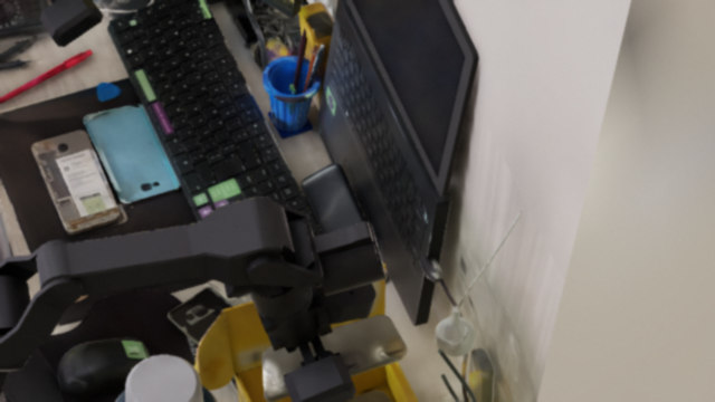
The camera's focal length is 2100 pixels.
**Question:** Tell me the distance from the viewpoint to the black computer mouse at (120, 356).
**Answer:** 2.32 m.

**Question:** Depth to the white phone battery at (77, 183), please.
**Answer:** 2.50 m.

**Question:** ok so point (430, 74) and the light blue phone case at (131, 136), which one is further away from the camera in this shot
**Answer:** The light blue phone case at (131, 136).

